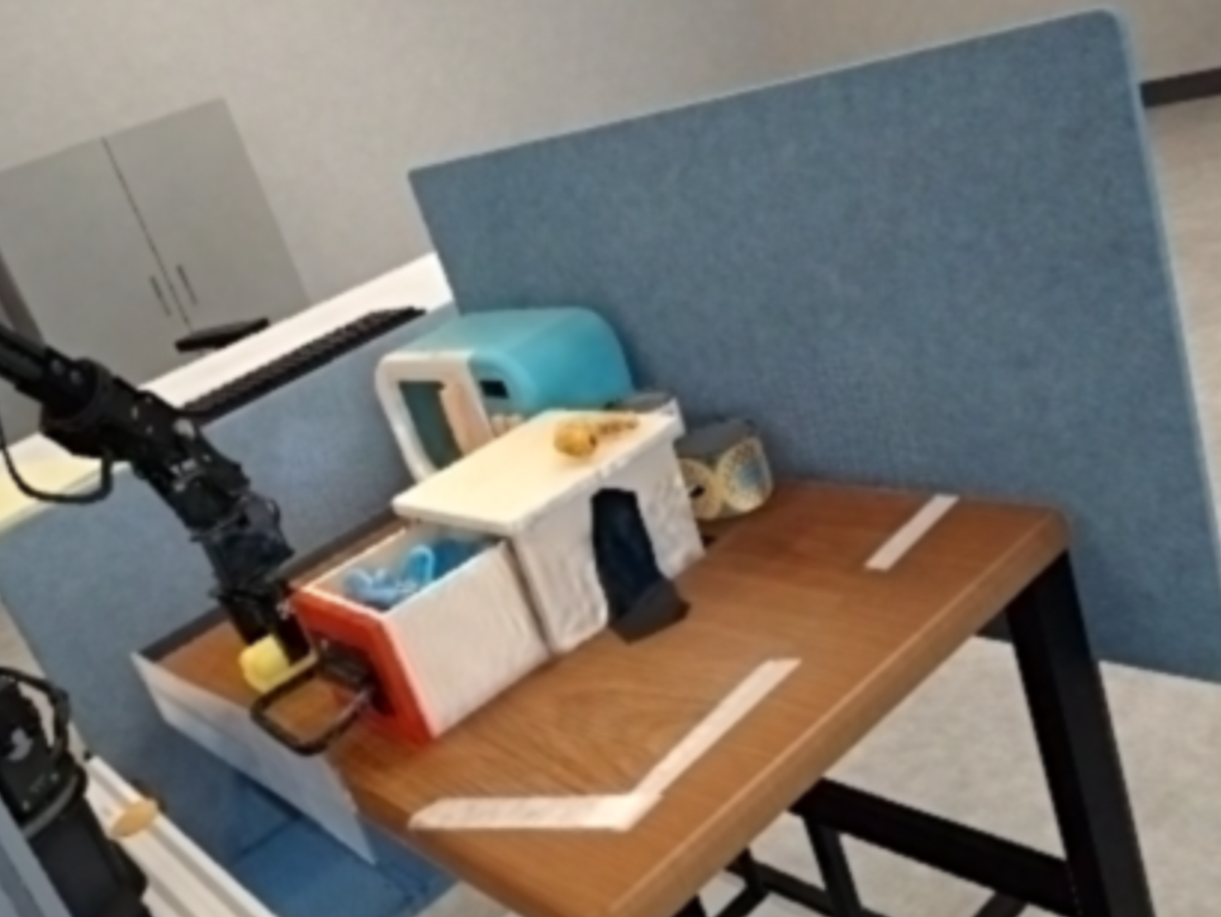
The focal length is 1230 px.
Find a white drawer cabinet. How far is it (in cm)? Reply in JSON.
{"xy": [620, 567], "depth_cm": 78.9}
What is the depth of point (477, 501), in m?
0.777
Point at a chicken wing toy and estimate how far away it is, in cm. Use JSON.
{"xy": [570, 436], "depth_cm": 77.0}
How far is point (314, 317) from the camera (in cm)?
206.6
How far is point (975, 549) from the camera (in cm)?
71.8
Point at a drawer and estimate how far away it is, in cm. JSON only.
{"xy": [483, 614], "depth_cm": 74.1}
